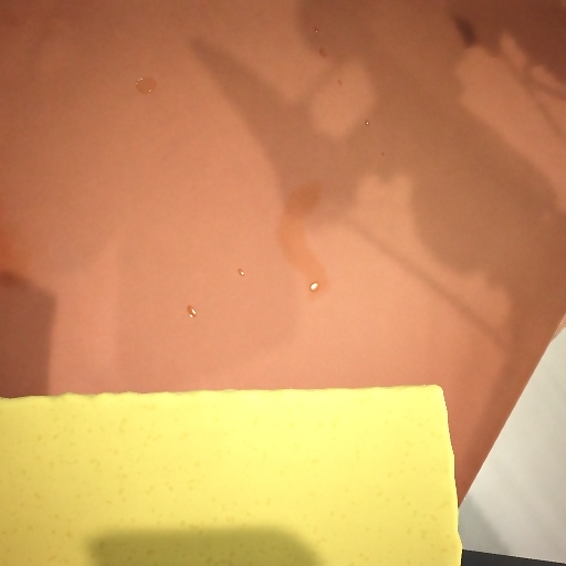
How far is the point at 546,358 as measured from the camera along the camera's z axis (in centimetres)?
148.6

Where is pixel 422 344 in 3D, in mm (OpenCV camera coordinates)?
(76, 33, 338)

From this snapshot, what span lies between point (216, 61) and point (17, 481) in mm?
247

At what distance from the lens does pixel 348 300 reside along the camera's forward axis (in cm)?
31.6

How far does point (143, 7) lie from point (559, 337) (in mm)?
1472

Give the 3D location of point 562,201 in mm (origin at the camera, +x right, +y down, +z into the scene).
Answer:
(193, -56, 430)

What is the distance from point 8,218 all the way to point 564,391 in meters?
1.516

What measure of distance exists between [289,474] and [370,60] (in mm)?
308

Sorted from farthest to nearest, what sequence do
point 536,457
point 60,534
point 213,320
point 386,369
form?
point 536,457, point 386,369, point 213,320, point 60,534

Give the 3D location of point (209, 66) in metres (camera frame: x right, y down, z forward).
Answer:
(-0.035, -0.102, 0.294)

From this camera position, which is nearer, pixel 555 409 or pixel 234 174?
pixel 234 174

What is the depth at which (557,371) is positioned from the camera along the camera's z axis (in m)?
1.500

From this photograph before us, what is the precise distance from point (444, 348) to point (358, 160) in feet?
0.375

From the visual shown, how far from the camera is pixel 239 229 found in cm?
28.8

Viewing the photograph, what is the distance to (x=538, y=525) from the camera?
138.1cm

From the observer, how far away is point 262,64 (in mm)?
311

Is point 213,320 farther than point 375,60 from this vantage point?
No

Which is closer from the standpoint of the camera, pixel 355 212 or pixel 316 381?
pixel 316 381

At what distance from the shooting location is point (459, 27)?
40.0 cm

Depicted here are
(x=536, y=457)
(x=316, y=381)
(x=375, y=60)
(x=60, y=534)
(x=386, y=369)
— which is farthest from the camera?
(x=536, y=457)

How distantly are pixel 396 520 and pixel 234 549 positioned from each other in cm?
2.3

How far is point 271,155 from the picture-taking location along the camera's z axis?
0.999ft

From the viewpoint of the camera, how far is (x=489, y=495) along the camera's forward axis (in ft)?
4.312
